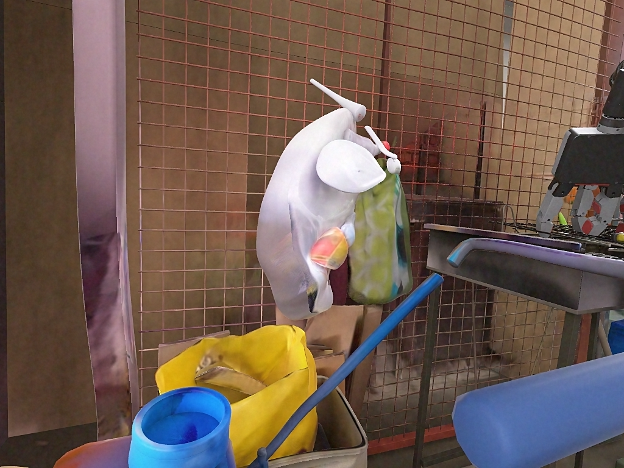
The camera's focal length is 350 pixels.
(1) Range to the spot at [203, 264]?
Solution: roughly 149.5 cm
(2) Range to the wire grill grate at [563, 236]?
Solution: roughly 74.2 cm
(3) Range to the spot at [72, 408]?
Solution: roughly 132.6 cm
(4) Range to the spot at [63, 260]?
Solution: roughly 127.9 cm
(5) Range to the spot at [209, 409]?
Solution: roughly 45.1 cm
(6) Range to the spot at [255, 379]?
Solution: roughly 74.9 cm
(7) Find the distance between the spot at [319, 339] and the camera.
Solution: roughly 102.6 cm
